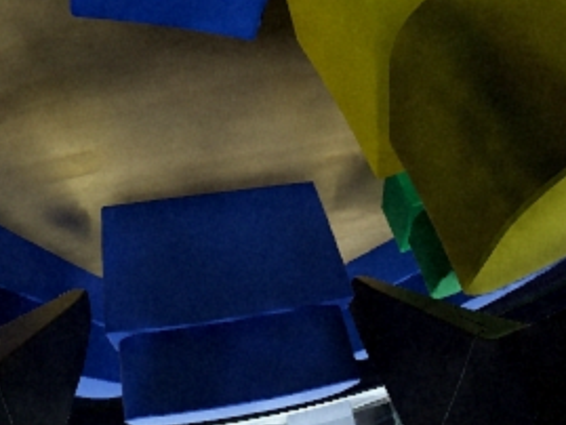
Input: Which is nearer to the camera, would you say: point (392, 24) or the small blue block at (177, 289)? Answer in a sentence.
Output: Of point (392, 24) and the small blue block at (177, 289), nearest the camera position is point (392, 24).
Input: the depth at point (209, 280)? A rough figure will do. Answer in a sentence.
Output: The distance from the camera to point (209, 280) comes out to 10 centimetres.
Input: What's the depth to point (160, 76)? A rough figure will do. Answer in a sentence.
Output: In this image, the depth of point (160, 76) is roughly 8 centimetres.
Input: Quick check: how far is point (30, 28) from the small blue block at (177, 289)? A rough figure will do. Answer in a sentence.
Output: The real-world distance between point (30, 28) and the small blue block at (177, 289) is approximately 7 centimetres.
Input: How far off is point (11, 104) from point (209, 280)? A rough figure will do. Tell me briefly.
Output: From point (209, 280) to point (11, 104) it is 6 centimetres.
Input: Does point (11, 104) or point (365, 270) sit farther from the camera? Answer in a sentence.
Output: Given point (11, 104) and point (365, 270), the farther one from the lens is point (365, 270).
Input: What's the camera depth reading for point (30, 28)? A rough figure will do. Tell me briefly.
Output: The camera is separated from point (30, 28) by 6 centimetres.
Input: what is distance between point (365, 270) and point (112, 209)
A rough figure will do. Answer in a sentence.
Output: The direct distance between point (365, 270) and point (112, 209) works out to 11 centimetres.
